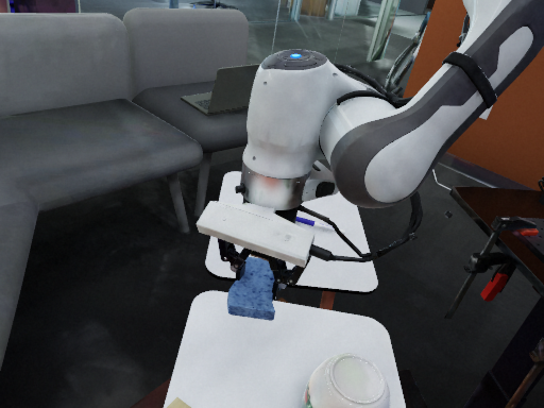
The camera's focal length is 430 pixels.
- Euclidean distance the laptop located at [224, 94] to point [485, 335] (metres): 1.45
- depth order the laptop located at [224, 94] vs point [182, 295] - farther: laptop located at [224, 94]
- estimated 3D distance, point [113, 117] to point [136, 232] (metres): 0.50
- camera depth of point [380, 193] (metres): 0.43
